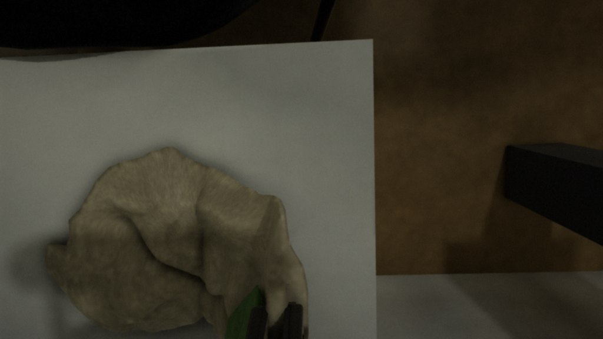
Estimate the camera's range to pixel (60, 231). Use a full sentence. The camera is separated from pixel (60, 231) by 26.1 cm.
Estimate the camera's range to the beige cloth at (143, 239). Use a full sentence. The camera is separated from the beige cloth at (143, 239) by 24.5 cm.
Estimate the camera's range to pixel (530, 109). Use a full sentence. The camera is separated from pixel (530, 109) by 94.5 cm.
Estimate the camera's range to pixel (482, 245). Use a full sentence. The camera is separated from pixel (482, 245) by 100.8 cm.
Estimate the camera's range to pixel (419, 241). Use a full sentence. The camera is separated from pixel (419, 241) by 100.6 cm.
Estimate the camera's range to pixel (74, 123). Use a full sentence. The camera is separated from pixel (74, 123) by 24.8 cm.
